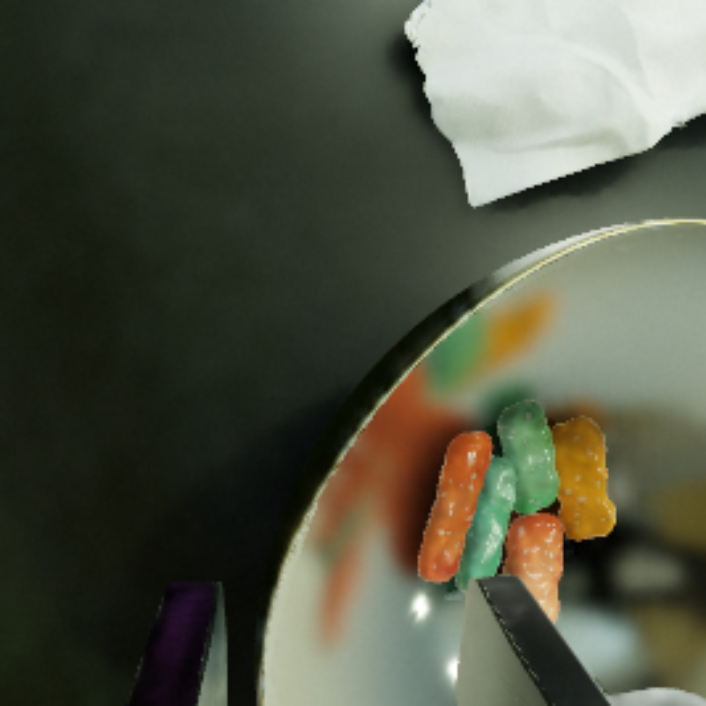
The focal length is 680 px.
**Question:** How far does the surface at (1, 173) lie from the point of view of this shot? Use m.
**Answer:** The camera is 0.119 m from the surface at (1, 173).

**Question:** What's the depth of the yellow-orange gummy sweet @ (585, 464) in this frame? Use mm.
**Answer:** About 146 mm.

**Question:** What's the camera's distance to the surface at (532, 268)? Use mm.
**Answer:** Maybe 81 mm.

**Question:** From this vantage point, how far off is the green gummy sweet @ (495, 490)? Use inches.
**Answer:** It's about 5.6 in away.

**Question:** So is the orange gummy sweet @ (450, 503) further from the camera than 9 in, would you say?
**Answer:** no

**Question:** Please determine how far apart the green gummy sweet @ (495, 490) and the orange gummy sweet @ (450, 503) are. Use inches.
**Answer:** ~0.4 in

